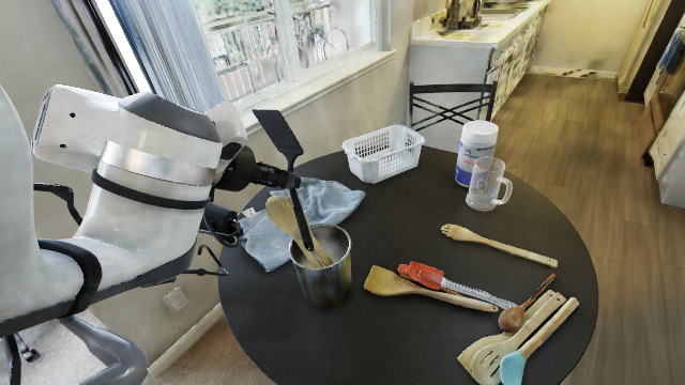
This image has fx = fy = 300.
The black spatula @ <291, 150> further away than the white plastic basket @ <365, 165>? (yes/no)
No.
depth of the dark chair @ <490, 89>
Around 155.8 cm.
What's the depth to the wooden utensil @ <451, 233>?
Around 89.7 cm.
Could you tell me how far apart the wooden utensil @ <451, 233> and the dark chair @ <490, 89> really are?
Around 102.7 cm.
If you measured from the camera, would the red kitchen utensil @ <427, 278> or pixel <191, 352> be closer?
The red kitchen utensil @ <427, 278>.
